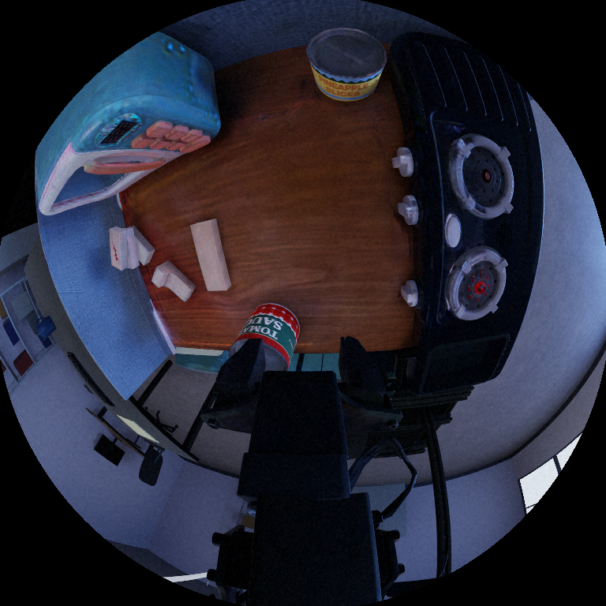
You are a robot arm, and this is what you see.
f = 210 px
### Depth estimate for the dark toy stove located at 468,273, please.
It's 0.170 metres away.

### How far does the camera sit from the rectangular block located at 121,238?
Its depth is about 0.208 metres.

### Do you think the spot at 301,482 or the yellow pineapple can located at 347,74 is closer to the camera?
The spot at 301,482 is closest.

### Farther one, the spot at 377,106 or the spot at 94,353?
The spot at 94,353 lies farther out.

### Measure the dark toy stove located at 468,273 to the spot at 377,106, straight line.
They're about 0.194 metres apart.

